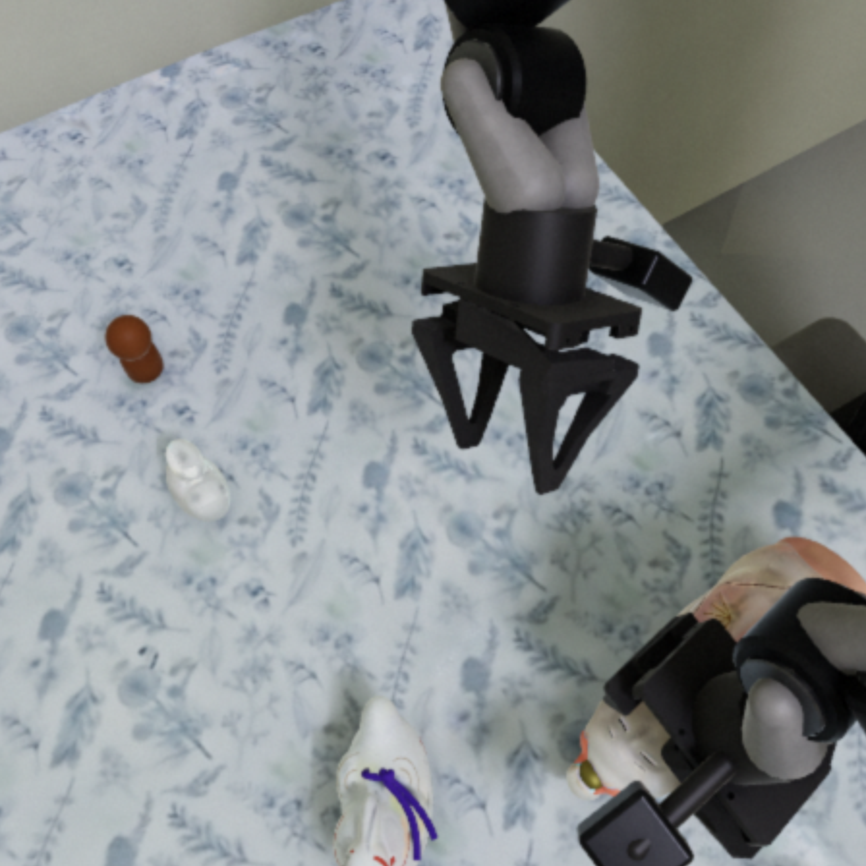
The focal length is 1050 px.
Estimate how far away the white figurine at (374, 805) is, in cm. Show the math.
Actual span ≈ 5.7 cm
Endpoints: (342, 804), (432, 809)
Span in pixels = √((432 − 342)² + (809 − 804)²) = 90 px
Depth = focal length × actual span ÷ span in pixels = 1050 × 5.7 ÷ 90 = 66.5 cm
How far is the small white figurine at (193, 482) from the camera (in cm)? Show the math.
Actual span ≈ 6.3 cm
Endpoints: (166, 455), (225, 514)
Span in pixels = √((225 − 166)² + (514 − 455)²) = 83 px
Depth = focal length × actual span ÷ span in pixels = 1050 × 6.3 ÷ 83 = 79.7 cm
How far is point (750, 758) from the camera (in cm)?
50.8
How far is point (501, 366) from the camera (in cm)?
58.9
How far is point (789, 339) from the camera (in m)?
1.491
